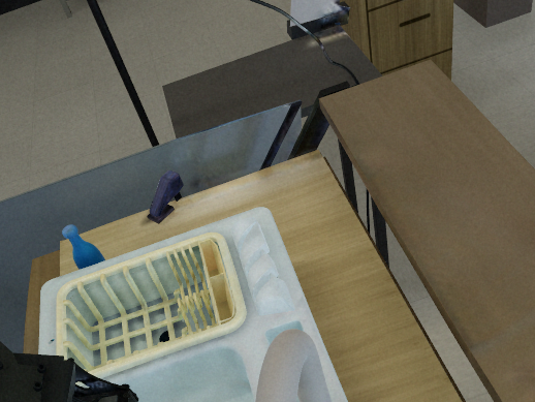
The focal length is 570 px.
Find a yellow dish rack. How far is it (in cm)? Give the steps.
Position in the image: (220, 292)
Edges: (55, 339), (237, 275)
Size in pixels = sqrt((237 - 55)**2 + (339 - 275)**2) = 193 px
Actual size ~ 18.5 cm
Depth = focal length * actual size / size in pixels = 570 * 18.5 / 193 = 54.6 cm
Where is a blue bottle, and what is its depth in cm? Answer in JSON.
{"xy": [81, 250], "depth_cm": 63.6}
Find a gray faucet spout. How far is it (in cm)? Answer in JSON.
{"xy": [276, 390], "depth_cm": 25.5}
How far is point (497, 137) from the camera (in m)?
0.600
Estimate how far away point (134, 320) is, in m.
0.621
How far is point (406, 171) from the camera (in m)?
0.600
